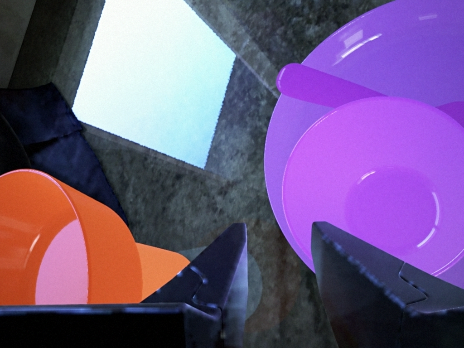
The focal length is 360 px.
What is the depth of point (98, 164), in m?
0.346
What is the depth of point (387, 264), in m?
0.075
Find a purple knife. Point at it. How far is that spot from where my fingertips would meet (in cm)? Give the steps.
Where the fingertips would meet: at (278, 238), depth ≈ 11.2 cm
Purple knife: at (302, 88), depth ≈ 23.3 cm
Forward = object depth - fingertip depth = 23.3 - 11.2 = 12.1 cm
Right of the fingertips ≈ 3.1 cm
Down from the fingertips ≈ -7.5 cm
Straight-line distance = sqrt(forward^2 + right^2 + down^2) = sqrt(12.1^2 + 3.1^2 + (-7.5)^2) = 14.6 cm
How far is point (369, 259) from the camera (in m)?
0.078
